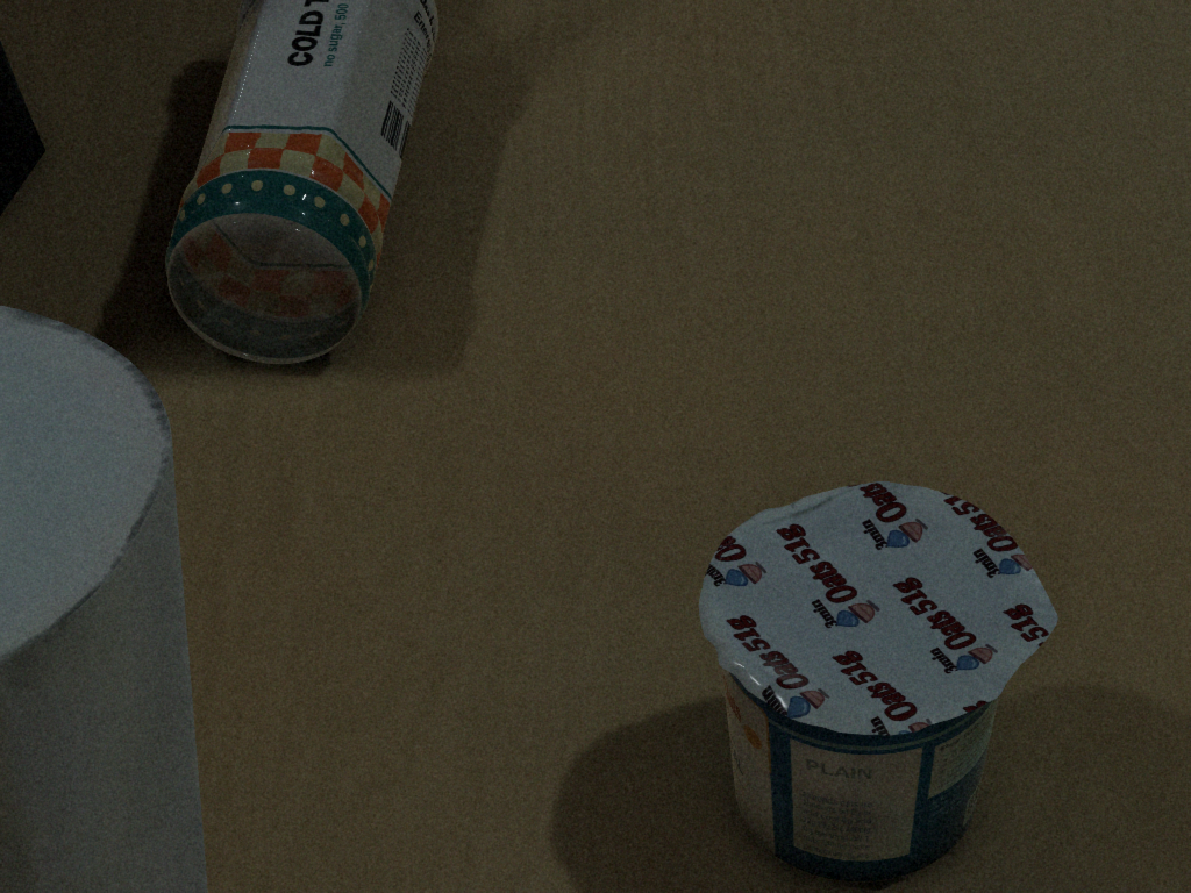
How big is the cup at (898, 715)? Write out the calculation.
True size ≈ 11.4 cm
Edges: (852, 484), (928, 866)
Size in the image = √((928 - 852)² + (866 - 484)²) = 389 px
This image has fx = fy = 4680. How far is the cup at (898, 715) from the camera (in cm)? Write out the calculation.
Depth = focal length × true size / size in the image = 4680 × 11.4 / 389 = 137.2 cm
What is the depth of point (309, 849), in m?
1.382
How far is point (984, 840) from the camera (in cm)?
138.3
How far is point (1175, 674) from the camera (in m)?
1.430
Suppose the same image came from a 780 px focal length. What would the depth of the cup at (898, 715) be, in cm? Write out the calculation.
Depth = focal length × true size / size in the image = 780 × 11.4 / 389 = 22.9 cm
